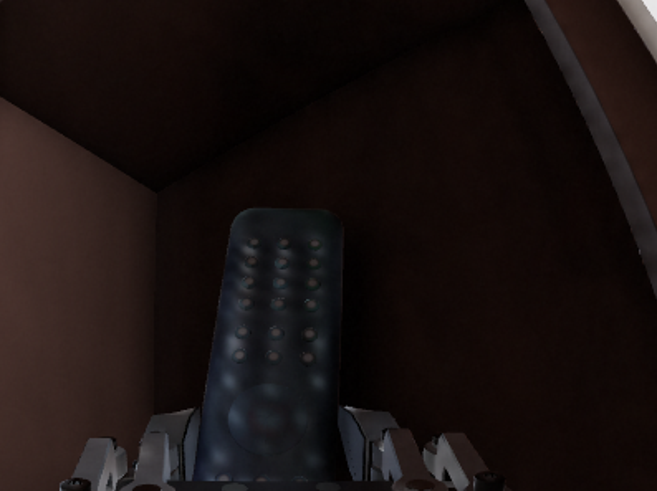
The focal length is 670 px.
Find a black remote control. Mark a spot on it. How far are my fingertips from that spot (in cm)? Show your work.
Where the fingertips would meet: at (268, 413), depth ~ 23.5 cm
Black remote control: at (262, 343), depth ~ 23.9 cm
Forward = object depth - fingertip depth = 23.9 - 23.5 = 0.4 cm
Right of the fingertips ~ -0.2 cm
Down from the fingertips ~ -2.5 cm
Total distance = sqrt(forward**2 + right**2 + down**2) = sqrt(0.4**2 + (-0.2)**2 + (-2.5)**2) = 2.5 cm
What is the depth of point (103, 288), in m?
0.341
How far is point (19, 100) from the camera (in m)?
0.325
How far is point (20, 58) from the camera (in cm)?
30.0
